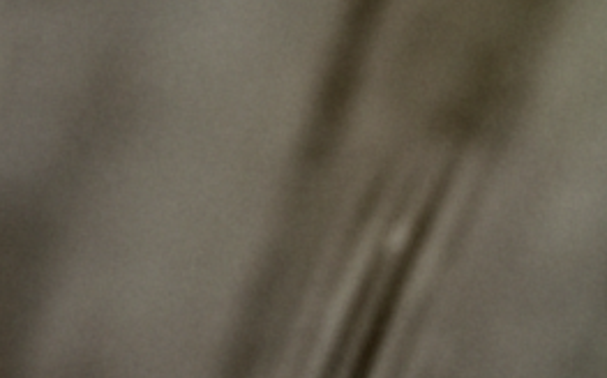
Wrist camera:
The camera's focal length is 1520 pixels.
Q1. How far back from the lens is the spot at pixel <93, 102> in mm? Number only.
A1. 443

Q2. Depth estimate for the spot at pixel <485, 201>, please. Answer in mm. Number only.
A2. 447

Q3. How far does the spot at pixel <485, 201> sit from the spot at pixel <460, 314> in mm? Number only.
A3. 37

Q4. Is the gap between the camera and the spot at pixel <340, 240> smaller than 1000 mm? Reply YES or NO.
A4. YES.

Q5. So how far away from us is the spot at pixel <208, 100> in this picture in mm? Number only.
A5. 441

